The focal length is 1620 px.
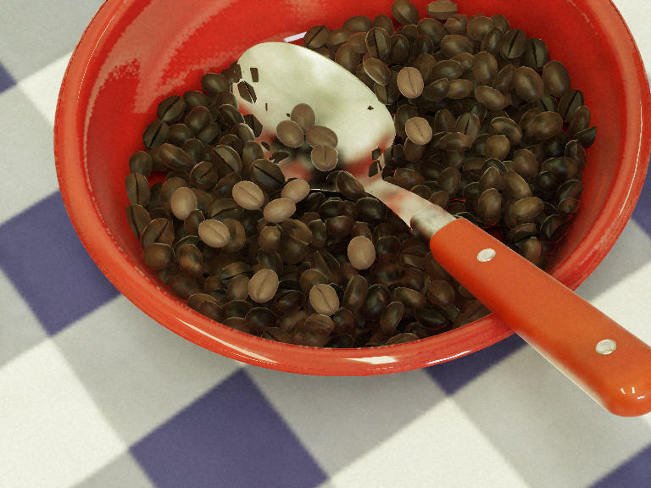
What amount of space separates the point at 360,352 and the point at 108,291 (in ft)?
0.354

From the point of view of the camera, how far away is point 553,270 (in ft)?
1.360

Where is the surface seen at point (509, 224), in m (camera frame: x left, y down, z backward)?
(-0.052, -0.006, -0.459)

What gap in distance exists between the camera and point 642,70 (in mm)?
445

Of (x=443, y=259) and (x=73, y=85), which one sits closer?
(x=443, y=259)

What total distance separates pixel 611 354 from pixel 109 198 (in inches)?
6.12

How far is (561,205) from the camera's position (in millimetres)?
451

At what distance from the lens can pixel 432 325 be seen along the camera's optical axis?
0.438 m

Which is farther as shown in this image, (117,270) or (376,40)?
(376,40)

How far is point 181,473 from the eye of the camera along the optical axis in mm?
450

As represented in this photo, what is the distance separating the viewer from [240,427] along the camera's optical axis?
45.6 cm

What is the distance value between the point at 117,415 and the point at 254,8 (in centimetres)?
13.3

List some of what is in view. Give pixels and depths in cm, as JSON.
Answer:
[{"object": "bean", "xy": [362, 246], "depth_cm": 44.2}]

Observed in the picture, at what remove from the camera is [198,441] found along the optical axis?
0.455m

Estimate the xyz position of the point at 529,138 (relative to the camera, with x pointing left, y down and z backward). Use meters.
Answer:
(-0.059, -0.031, -0.471)

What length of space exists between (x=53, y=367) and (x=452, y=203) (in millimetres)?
125

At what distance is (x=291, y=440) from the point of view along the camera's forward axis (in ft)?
1.487

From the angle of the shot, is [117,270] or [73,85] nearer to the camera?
[117,270]
